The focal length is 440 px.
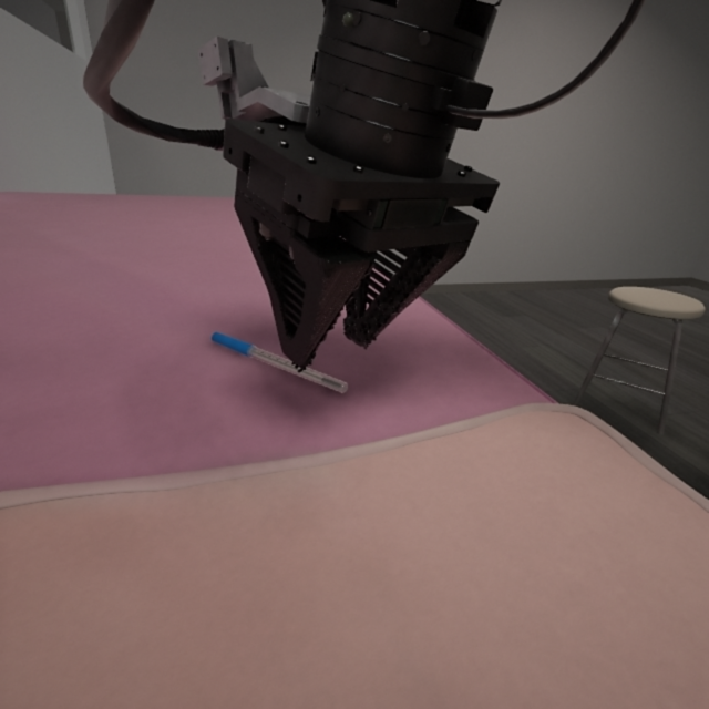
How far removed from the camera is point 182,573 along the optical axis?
0.15 meters

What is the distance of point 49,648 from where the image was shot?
12.7cm

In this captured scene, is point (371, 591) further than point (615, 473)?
No

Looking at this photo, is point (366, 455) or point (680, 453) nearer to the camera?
point (366, 455)

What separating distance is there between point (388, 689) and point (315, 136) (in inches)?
6.99

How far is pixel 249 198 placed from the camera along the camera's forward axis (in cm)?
17.6

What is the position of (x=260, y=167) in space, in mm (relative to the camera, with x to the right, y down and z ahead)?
(-33, -65, 155)

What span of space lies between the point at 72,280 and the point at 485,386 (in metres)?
0.44

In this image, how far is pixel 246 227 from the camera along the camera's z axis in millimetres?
189

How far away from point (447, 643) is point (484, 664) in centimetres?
1.1

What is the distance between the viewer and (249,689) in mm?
120

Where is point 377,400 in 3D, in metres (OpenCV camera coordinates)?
(0.014, 0.028, 0.269)

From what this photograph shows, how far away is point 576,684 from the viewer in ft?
0.41

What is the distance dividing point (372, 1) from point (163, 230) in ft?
2.47

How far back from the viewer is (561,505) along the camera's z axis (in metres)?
0.19

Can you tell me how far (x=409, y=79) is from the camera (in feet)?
0.46

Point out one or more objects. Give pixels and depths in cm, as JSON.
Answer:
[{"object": "stick thermometer", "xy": [316, 378], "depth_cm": 28.2}]
